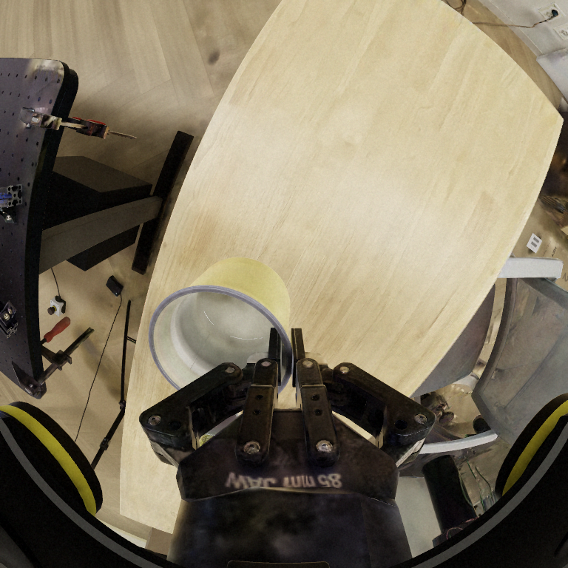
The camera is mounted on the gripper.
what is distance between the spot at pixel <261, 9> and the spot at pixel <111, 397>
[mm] 2165 millimeters
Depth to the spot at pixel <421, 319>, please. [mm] 414 millimeters
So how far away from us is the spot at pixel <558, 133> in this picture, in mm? 276 millimeters
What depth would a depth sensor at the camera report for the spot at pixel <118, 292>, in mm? 1118 millimeters
